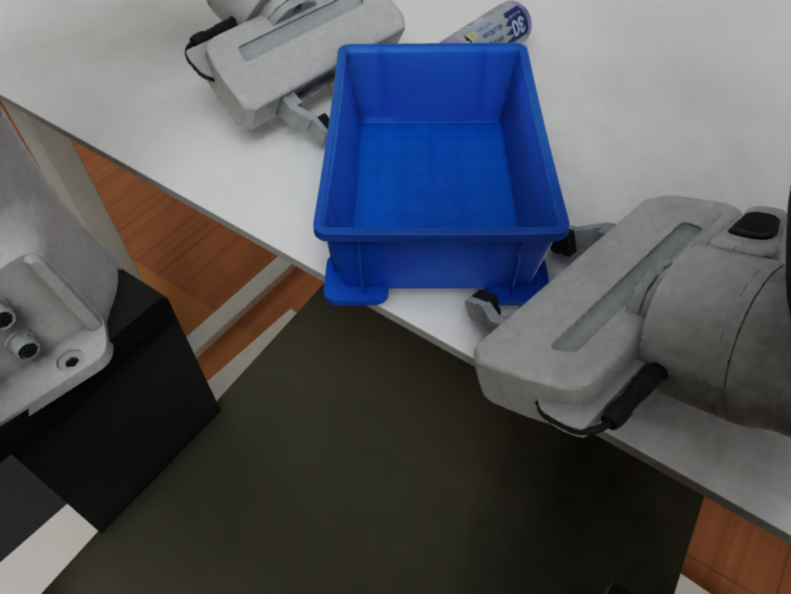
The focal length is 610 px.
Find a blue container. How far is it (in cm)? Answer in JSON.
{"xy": [413, 153], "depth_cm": 55.0}
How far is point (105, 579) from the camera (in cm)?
49.1
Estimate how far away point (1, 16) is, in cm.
73.4
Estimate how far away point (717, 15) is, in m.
0.71
